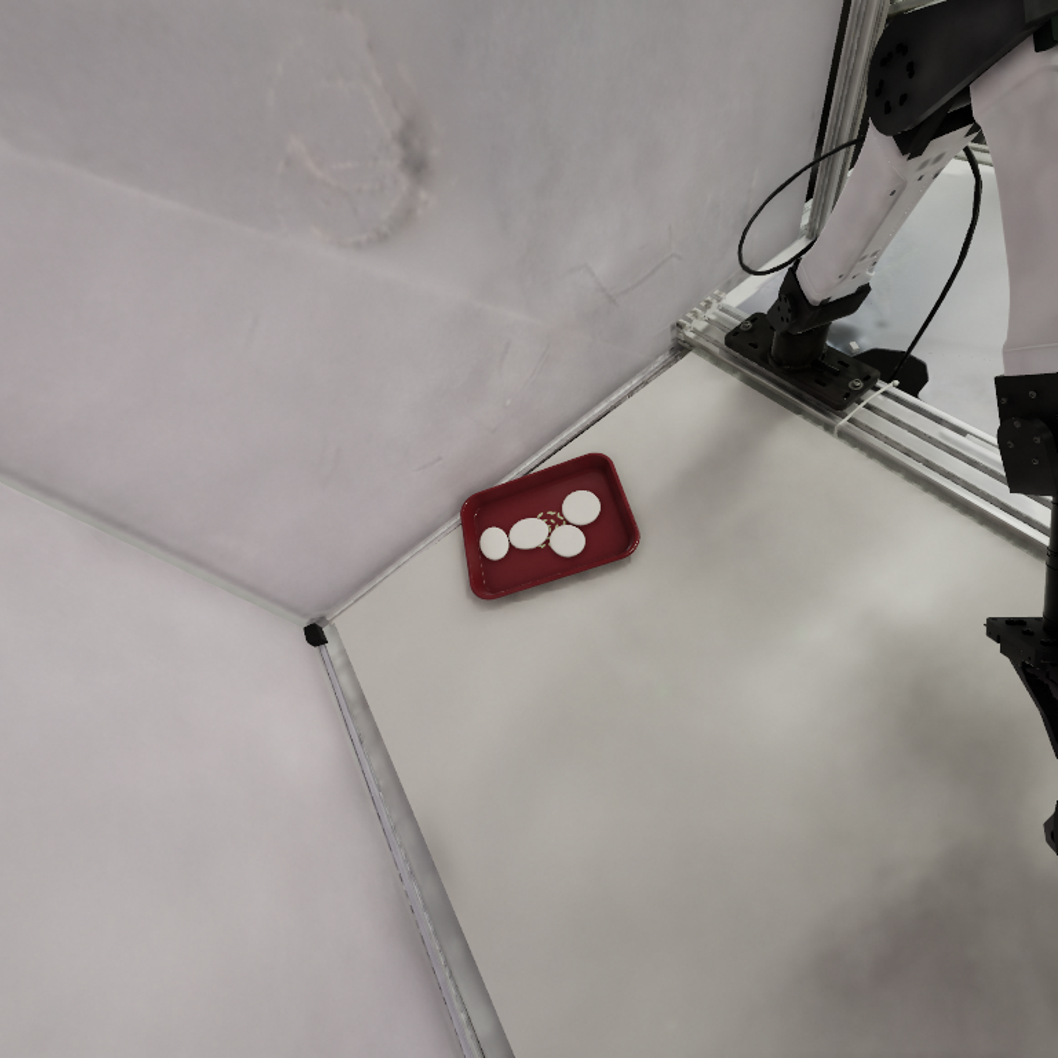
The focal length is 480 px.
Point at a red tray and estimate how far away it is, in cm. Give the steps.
Location: (550, 488)
Edge pixels: (465, 552), (626, 499)
Size in the image = √((626 - 465)² + (552 - 499)²) = 169 px
Actual size ≈ 23.8 cm
Distance = focal length × actual size / size in the image = 480 × 23.8 / 169 = 67.6 cm
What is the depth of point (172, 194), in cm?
35.7
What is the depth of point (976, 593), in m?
0.494
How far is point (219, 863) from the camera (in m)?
0.366
